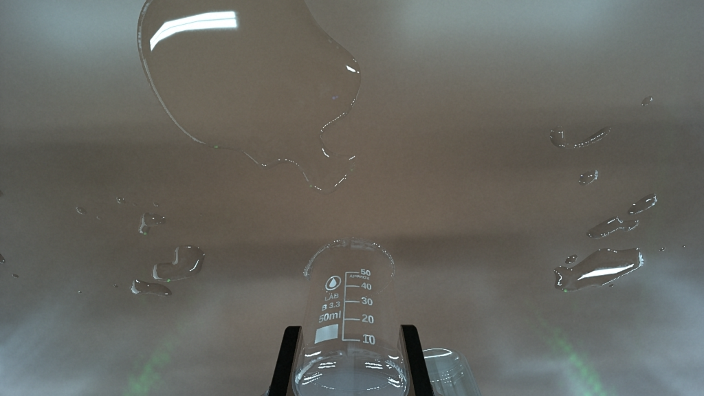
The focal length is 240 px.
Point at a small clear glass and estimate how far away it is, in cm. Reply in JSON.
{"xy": [327, 357], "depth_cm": 7.6}
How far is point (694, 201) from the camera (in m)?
0.152
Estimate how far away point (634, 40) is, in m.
0.104
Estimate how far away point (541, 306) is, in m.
0.209
